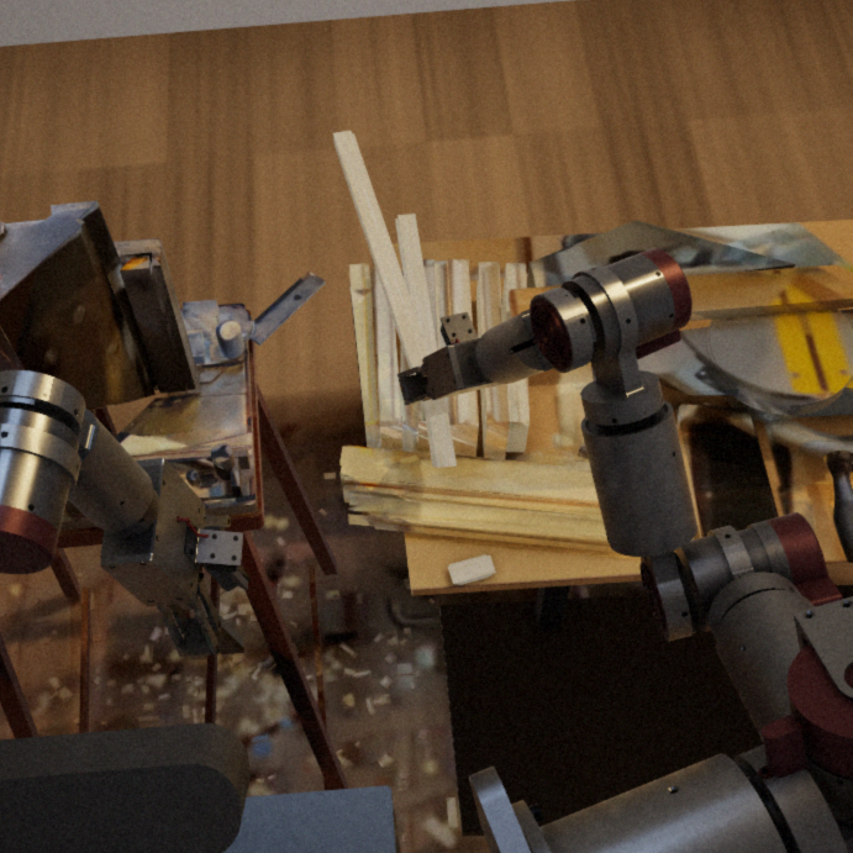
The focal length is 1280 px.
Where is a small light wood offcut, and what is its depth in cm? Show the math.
Position in the image: (466, 573)
Edge pixels: (450, 575), (493, 564)
Size in the image = √((493 − 450)² + (575 − 564)²) = 44 px
True size ≈ 4.8 cm
Distance = focal length × true size / size in the image = 1280 × 4.8 / 44 = 139.6 cm
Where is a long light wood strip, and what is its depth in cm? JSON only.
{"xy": [419, 352], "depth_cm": 131.9}
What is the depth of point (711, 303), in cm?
143.3
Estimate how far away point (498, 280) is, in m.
1.492
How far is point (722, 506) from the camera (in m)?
1.396
